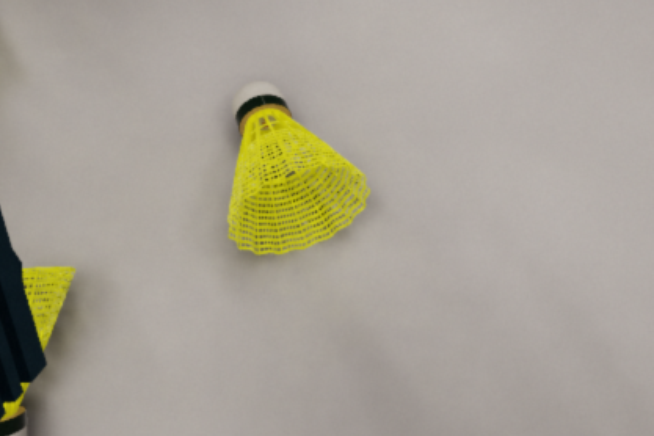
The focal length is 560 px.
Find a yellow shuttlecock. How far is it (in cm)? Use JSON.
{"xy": [259, 107], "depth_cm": 26.0}
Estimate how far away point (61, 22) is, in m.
0.287
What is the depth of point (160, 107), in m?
0.282
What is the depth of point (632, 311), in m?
0.291
